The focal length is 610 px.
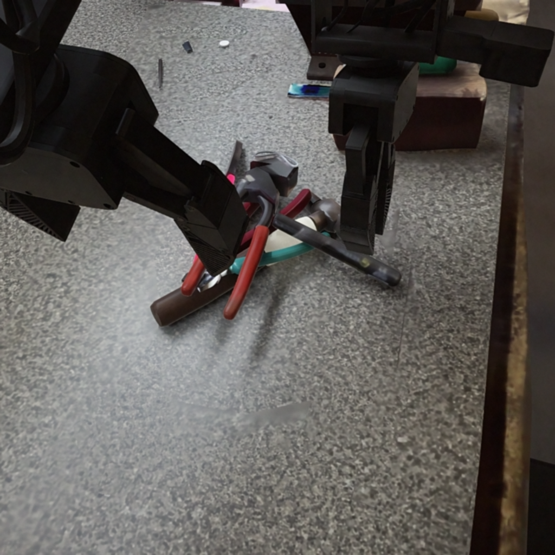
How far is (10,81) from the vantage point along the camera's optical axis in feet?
0.752

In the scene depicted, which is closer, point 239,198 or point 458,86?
point 239,198

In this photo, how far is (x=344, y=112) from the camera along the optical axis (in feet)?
1.612

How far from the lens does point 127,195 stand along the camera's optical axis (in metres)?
0.299

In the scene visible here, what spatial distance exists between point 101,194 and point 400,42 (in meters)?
0.291

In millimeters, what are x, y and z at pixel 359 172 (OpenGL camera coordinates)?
(67, 86, -504)

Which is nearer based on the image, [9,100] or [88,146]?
[9,100]

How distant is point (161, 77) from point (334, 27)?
17.82 inches

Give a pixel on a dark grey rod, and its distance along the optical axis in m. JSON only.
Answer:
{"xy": [341, 255], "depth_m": 0.616}

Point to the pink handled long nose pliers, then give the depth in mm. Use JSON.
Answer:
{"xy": [234, 161], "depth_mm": 724}

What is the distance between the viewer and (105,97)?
0.852 ft

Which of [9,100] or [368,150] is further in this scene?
[368,150]

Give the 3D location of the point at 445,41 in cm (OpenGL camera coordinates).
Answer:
(12.2, 17.2, -44.6)

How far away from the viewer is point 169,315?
588mm

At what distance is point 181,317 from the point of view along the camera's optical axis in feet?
1.971

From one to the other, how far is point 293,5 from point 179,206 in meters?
0.613

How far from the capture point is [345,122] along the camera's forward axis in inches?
19.71

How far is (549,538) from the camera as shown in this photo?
3.877 ft

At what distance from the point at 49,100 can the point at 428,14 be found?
0.678 meters
